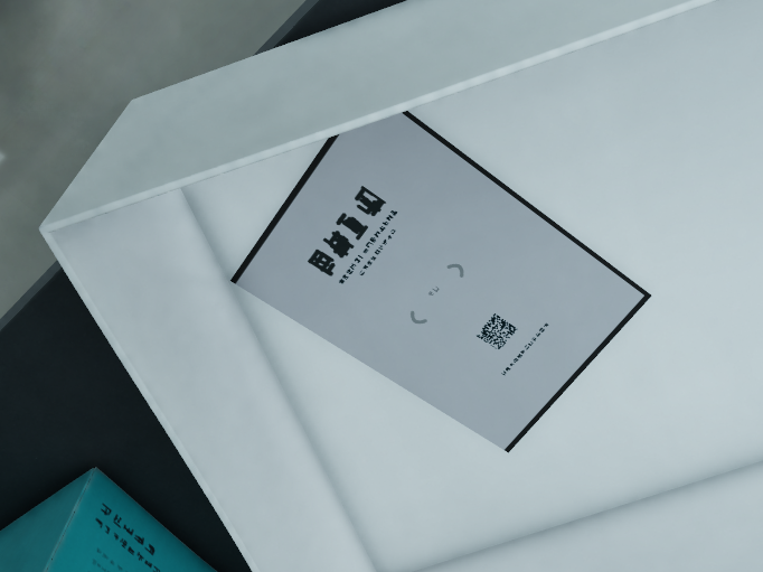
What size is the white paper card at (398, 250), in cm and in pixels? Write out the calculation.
Physical size ≈ 16.7 cm
Edges: (298, 181), (579, 375)
Size in the image = sqrt((579 - 298)^2 + (375 - 181)^2) = 341 px
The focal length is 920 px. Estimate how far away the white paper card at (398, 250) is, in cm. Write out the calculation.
Depth = focal length * physical size / size in the image = 920 * 16.7 / 341 = 45.1 cm
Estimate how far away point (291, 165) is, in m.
0.400
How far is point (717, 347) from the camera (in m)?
0.472
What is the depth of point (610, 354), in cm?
46.7
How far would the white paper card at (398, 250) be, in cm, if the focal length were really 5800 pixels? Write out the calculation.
Depth = focal length * physical size / size in the image = 5800 * 16.7 / 341 = 284.0 cm
